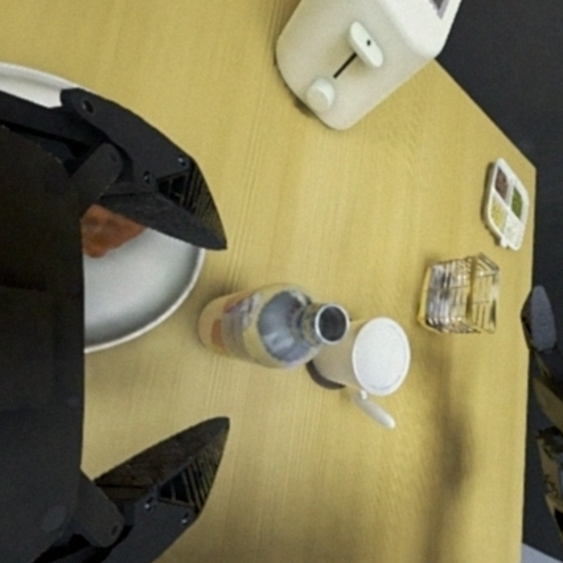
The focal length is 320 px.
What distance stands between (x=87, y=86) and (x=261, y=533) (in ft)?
1.529

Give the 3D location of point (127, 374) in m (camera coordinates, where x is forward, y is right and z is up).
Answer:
(0.315, -0.122, -0.089)

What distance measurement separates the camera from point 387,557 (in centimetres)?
39.5

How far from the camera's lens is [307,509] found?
35.9 centimetres

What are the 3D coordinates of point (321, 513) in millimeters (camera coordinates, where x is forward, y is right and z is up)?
(366, 62, -299)

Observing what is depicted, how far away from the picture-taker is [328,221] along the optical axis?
43.3 cm

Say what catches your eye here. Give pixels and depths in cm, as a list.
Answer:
- white divided tray [504, 200]: 62.4 cm
- white cup [372, 358]: 31.8 cm
- drink bottle [290, 319]: 20.4 cm
- metal wire utensil holder [443, 279]: 52.1 cm

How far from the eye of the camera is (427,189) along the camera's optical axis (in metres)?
0.536

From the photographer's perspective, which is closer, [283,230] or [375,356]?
[375,356]

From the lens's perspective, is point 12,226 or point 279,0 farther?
point 279,0

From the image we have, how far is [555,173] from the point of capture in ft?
2.836

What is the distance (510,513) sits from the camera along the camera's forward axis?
537mm

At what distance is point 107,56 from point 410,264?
1.407 ft

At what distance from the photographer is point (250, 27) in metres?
0.424

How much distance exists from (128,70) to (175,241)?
0.160 metres

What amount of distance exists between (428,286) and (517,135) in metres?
0.667

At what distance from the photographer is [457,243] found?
559 millimetres
